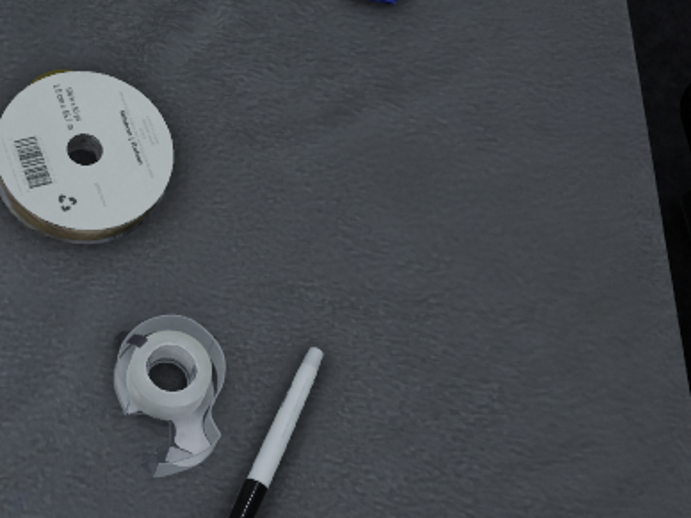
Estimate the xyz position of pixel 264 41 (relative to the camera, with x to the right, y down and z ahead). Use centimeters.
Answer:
(-4.9, -13.1, 104.6)

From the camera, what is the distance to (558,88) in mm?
1078

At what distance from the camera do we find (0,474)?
0.897m

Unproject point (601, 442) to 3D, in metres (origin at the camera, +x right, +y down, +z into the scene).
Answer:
(0.140, 0.100, 0.982)

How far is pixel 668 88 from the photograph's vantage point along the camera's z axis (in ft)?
6.559

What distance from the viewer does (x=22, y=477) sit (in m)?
0.898

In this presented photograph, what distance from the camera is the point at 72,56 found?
3.317ft

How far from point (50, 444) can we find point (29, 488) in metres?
0.026

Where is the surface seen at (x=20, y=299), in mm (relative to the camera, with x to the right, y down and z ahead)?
(-176, 22, 940)

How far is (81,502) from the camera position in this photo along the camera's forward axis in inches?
35.44

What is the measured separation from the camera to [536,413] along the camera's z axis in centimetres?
98.1

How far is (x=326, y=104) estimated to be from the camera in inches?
40.74

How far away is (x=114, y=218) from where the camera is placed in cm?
95.0
